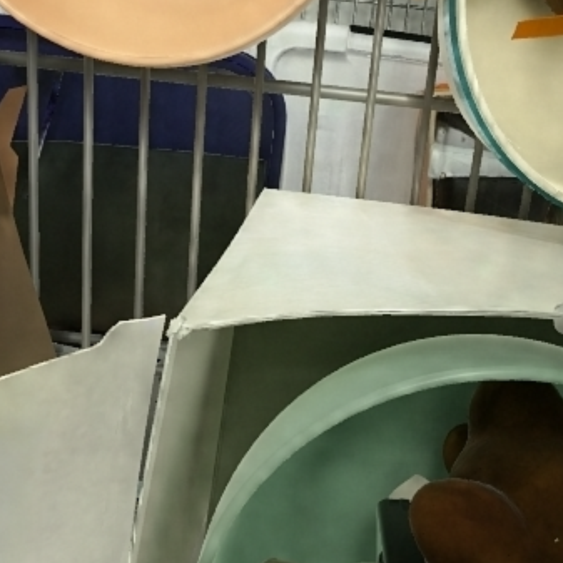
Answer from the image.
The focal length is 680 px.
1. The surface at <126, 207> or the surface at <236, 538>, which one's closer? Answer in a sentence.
Between the surface at <236, 538> and the surface at <126, 207>, the one more in the foreground is the surface at <236, 538>.
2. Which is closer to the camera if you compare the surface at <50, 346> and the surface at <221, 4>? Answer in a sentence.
In the depth comparison of the surface at <50, 346> and the surface at <221, 4>, the closer one is the surface at <221, 4>.
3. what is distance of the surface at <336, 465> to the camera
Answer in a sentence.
The distance between the camera and the surface at <336, 465> comes out to 18.2 cm.
